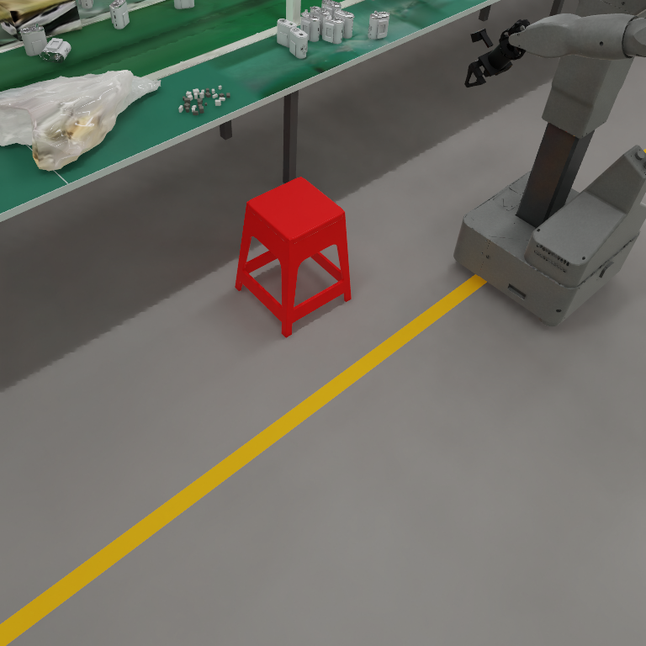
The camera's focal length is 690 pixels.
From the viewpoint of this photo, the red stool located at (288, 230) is 222 cm away.
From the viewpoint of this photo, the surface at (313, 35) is 241 cm away.
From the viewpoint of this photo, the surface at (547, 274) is 239 cm away.
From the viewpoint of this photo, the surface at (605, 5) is 193 cm away.
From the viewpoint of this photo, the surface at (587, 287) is 246 cm away.
